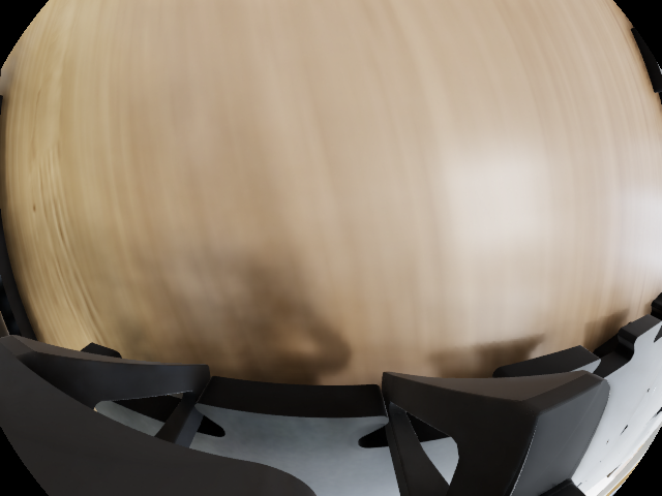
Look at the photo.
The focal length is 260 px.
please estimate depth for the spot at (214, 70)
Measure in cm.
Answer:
About 8.4cm from the camera.
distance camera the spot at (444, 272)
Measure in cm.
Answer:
10.0cm from the camera.
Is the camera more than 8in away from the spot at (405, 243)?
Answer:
no
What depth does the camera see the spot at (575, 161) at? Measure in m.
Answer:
It's roughly 0.087m from the lens.
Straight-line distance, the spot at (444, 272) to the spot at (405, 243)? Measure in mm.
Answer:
My estimate is 22mm.
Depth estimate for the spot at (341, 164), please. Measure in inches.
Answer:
Roughly 3.6in.
